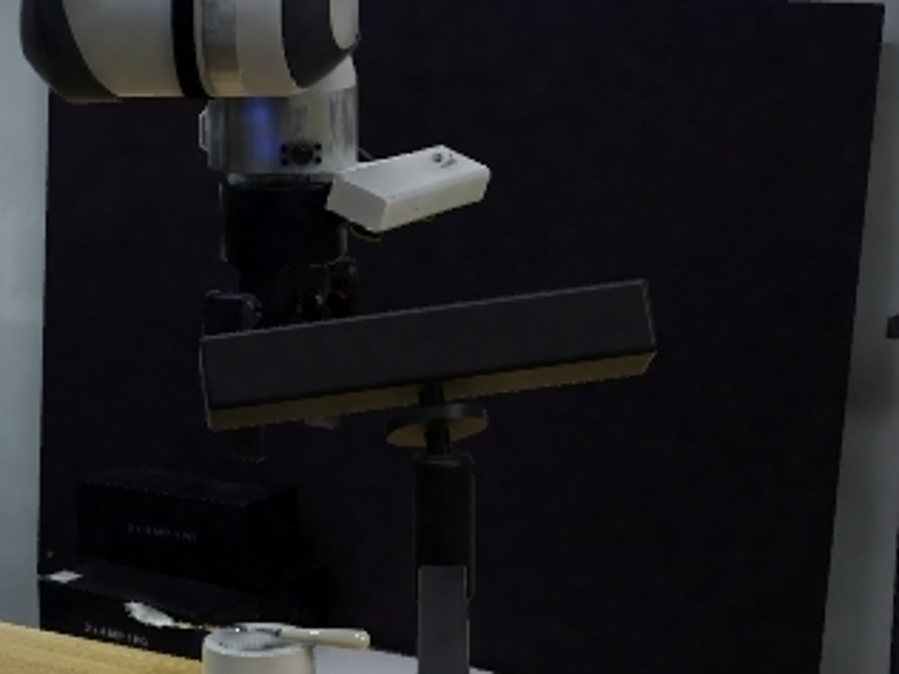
(1) What's the span of the black box seen at [217, 513] along its longest direction? In cm, please. Number only.
Solution: 22
(2) What is the depth value of the black box seen at [217, 513]? In cm, please. Number only.
Solution: 247
